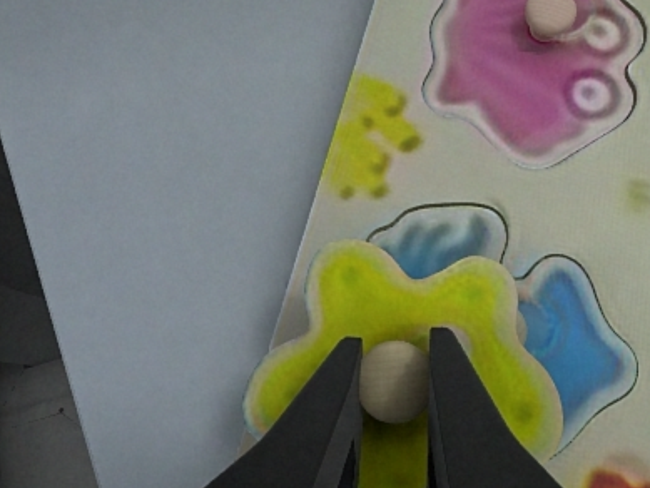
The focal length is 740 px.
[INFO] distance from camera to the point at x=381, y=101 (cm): 17.4
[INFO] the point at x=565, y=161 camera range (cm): 16.6
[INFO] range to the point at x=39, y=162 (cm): 18.8
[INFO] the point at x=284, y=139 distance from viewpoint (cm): 18.2
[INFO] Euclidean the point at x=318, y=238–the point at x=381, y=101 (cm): 3.6
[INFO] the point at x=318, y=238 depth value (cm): 16.8
